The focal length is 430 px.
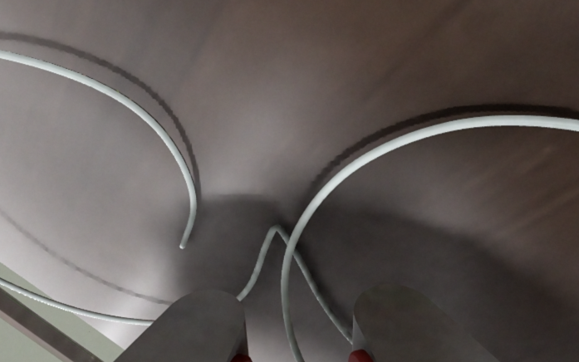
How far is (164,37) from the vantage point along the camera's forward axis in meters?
0.136

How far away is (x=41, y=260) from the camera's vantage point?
0.251 m

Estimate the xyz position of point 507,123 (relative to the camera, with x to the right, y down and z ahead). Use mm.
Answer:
(52, -14, 102)

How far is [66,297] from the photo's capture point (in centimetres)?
26.7

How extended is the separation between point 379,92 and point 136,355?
9.0 cm

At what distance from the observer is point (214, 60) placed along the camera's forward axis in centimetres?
13.5

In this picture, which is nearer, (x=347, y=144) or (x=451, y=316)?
(x=347, y=144)

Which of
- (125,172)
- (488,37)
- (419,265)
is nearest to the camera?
(488,37)

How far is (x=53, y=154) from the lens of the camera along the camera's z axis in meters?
0.190

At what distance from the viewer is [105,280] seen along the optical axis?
240mm

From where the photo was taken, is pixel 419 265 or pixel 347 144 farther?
pixel 419 265

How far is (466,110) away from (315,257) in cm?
8.4

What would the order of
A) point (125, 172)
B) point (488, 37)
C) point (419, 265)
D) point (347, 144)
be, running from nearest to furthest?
point (488, 37), point (347, 144), point (419, 265), point (125, 172)

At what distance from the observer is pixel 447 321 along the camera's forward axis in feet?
0.319

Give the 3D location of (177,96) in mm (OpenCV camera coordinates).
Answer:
(-39, -30, 148)

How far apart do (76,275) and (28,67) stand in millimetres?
129

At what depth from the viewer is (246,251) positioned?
18.6 cm

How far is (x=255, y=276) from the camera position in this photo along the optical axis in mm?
182

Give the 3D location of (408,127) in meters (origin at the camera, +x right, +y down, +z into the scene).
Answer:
(0.035, -0.016, 0.127)

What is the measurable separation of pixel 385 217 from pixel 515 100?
0.187 feet

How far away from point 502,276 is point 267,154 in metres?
0.090

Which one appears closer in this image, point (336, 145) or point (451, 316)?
point (336, 145)
